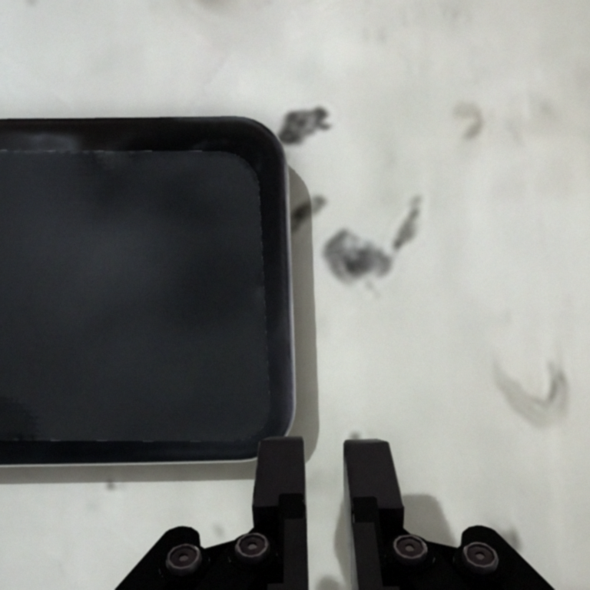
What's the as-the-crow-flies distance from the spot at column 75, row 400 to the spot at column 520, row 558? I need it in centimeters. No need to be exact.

Looks like 10 centimetres.

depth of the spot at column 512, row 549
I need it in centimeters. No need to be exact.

It's 10 centimetres away.

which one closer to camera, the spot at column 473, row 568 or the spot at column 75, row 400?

Should be the spot at column 473, row 568.

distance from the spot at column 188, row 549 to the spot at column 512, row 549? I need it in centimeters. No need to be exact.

Approximately 5 centimetres.

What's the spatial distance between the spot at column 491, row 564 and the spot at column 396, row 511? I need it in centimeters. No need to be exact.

Somewhere around 2 centimetres.

